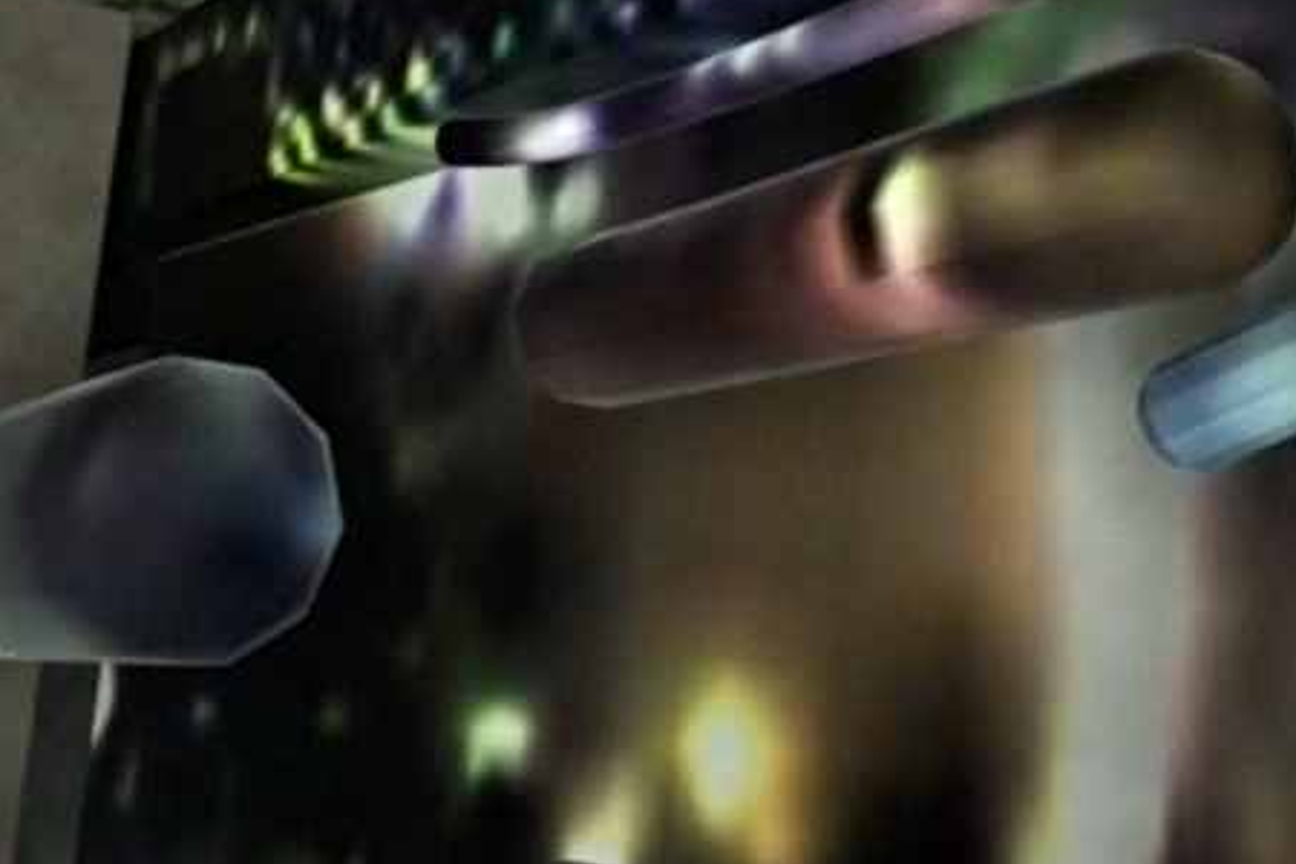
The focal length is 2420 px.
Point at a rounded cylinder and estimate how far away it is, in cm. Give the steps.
Pixel: (1018, 194)
Opposite edges: (890, 136), (930, 345)
Size in pixels = sqrt((930 - 890)**2 + (345 - 136)**2) = 213 px
Real size ~ 1.7 cm
Distance from the camera = focal length * real size / size in pixels = 2420 * 1.7 / 213 = 19.3 cm
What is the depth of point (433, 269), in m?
0.332
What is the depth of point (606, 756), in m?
0.272
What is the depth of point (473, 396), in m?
0.315
